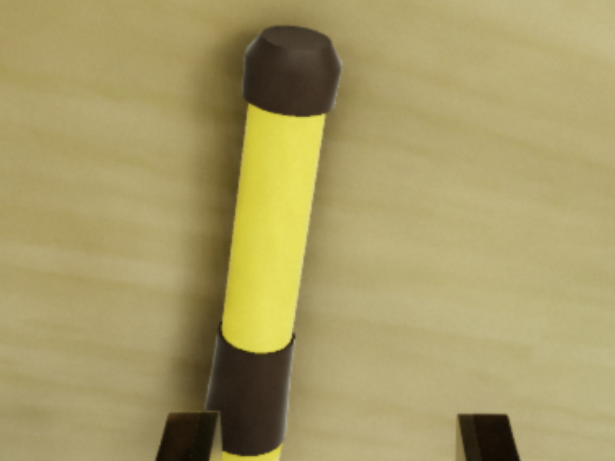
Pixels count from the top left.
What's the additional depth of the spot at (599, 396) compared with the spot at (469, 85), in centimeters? 5.1 cm.
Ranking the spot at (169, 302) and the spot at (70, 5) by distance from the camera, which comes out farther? The spot at (169, 302).
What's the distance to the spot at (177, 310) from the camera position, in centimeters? 19.3 cm.
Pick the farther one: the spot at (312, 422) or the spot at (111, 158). The spot at (312, 422).
